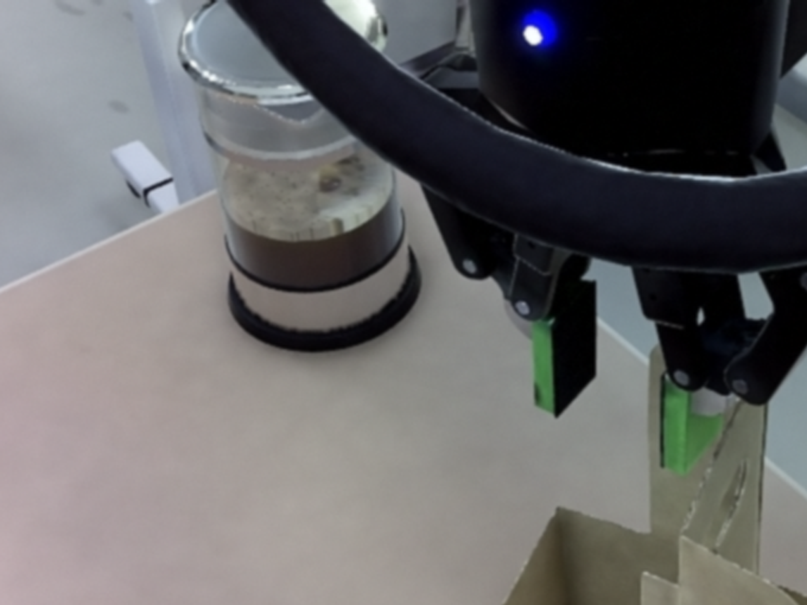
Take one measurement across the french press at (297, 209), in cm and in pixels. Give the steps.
Physical span ≈ 9.0 cm
Endpoints: (223, 222), (399, 193)
Span in pixels = sqrt((399 - 223)^2 + (222 - 193)^2) = 178 px
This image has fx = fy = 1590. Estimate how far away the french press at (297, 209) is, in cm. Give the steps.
Depth = focal length * physical span / span in pixels = 1590 * 9.0 / 178 = 80.4 cm
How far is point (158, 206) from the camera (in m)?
2.220
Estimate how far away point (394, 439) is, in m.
0.795
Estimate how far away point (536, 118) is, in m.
0.365
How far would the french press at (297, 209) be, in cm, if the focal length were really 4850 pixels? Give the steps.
Depth = focal length * physical span / span in pixels = 4850 * 9.0 / 178 = 245.2 cm
